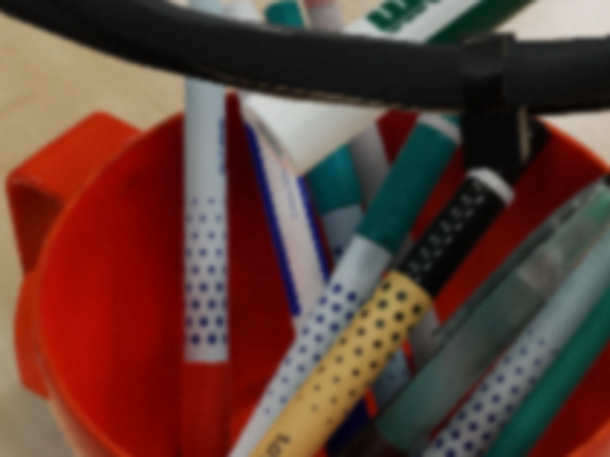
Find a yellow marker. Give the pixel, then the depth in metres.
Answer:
(354,368), 0.401 metres

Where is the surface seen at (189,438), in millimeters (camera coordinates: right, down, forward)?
(-27, 48, 416)

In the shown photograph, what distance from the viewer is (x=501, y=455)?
1.282 ft

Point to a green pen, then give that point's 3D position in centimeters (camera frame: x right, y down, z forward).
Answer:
(605, 325), at (6.5, 2.1, 38.4)

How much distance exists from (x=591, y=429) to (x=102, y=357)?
11.7cm

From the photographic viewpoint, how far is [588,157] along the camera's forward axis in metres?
0.41

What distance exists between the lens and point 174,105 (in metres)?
0.56

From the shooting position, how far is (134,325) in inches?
17.19

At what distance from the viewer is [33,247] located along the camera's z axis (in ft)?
1.48

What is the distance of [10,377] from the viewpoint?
0.48 metres

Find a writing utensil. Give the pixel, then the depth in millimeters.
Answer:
(432, 391), 395 millimeters

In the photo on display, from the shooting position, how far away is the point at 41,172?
0.43 metres

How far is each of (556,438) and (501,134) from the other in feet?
1.02

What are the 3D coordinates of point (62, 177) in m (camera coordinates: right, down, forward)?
(-0.057, -0.012, 0.425)

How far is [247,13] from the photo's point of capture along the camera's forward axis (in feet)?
1.39
